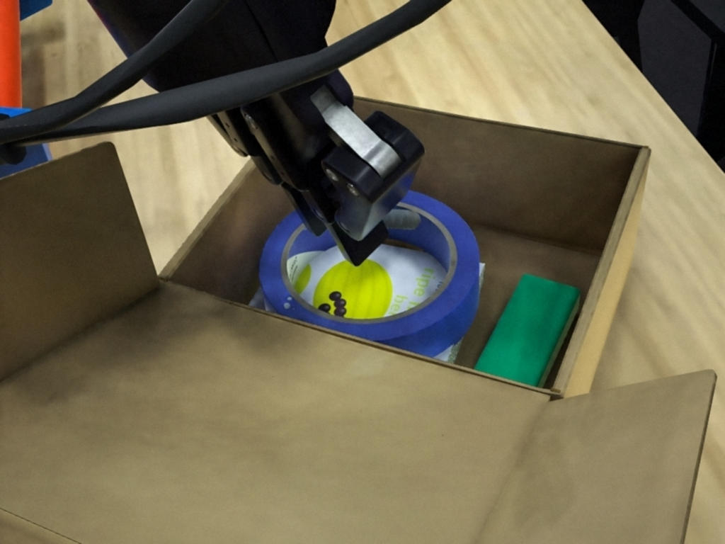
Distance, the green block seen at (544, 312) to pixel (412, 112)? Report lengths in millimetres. 118 mm
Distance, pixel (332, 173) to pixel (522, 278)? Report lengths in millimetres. 166 mm
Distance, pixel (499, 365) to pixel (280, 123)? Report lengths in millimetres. 156 mm
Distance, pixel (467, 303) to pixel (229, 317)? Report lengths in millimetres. 111 mm
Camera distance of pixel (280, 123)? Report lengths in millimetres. 321 mm
